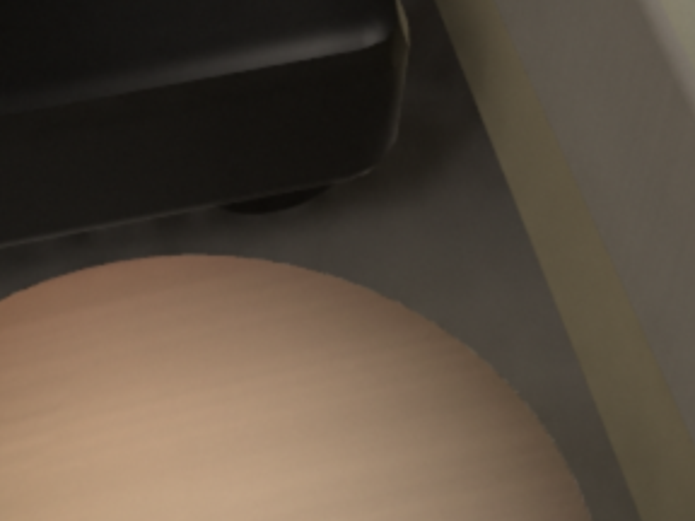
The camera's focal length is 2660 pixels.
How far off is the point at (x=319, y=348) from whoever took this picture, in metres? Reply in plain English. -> 1.56 m from the camera.
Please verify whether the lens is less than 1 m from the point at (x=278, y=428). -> nope
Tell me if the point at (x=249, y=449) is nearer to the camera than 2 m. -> yep
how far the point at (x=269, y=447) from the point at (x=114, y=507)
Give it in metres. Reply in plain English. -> Roughly 0.10 m.
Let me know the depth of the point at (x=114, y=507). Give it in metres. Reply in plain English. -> 1.49 m.
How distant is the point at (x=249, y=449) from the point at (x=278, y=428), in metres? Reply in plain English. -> That's roughly 0.02 m.
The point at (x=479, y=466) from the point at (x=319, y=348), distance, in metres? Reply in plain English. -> About 0.12 m.
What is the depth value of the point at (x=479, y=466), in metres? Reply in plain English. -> About 1.52 m from the camera.
